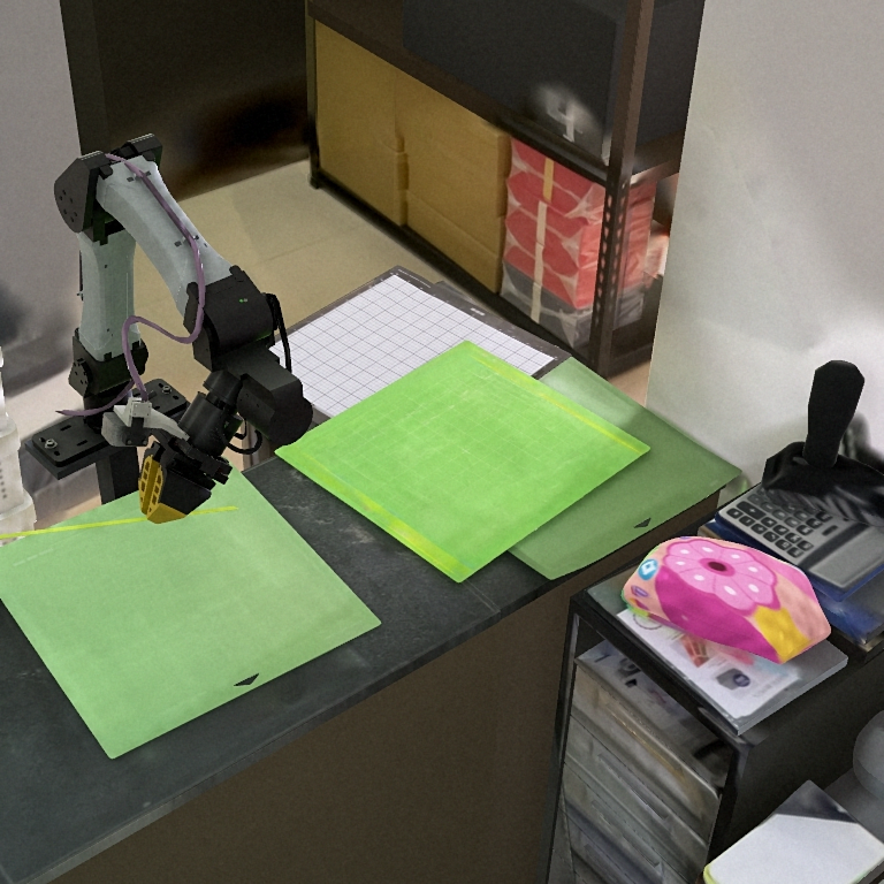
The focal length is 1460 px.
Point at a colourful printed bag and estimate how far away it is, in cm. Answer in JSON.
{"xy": [741, 615], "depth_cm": 152.1}
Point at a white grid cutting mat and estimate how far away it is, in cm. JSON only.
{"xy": [383, 313], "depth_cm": 214.0}
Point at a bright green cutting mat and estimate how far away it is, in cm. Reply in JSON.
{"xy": [437, 441], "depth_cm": 191.5}
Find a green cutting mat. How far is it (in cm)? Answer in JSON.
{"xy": [601, 517], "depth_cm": 181.3}
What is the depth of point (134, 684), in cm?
158.2
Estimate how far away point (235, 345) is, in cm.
150.4
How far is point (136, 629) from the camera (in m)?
1.645
